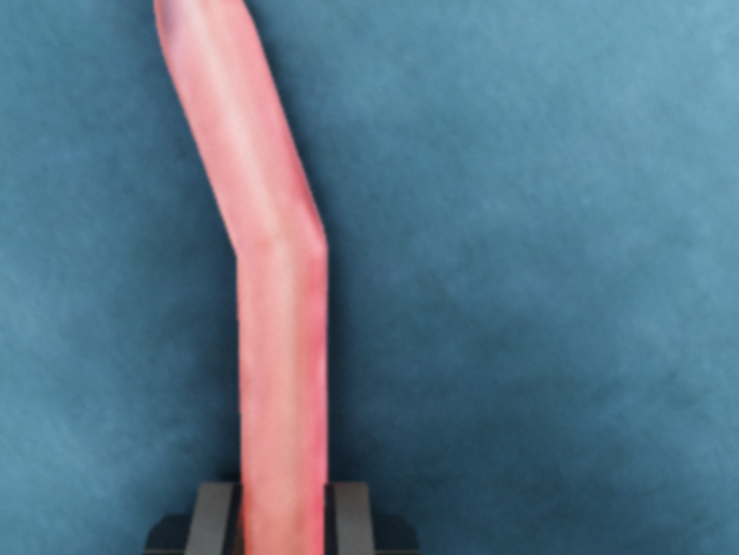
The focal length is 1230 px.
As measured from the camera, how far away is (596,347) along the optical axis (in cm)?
19.3

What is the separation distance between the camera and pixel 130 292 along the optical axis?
18.6cm

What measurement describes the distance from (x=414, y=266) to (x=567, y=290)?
0.02 metres

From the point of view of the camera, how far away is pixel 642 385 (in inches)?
7.69

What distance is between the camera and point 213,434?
19.5cm

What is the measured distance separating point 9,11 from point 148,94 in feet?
0.07

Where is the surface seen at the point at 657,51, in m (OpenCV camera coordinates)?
(0.041, -0.032, 0.178)

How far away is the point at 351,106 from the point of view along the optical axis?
179mm

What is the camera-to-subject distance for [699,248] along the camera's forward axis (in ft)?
0.62

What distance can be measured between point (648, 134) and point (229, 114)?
6.2cm

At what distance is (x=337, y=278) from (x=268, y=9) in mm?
41

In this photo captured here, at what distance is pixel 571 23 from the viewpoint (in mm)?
176

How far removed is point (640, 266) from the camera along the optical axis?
0.619ft

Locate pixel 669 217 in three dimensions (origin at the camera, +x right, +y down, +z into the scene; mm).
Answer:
(45, -9, 186)

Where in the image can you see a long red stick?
(219, 29)
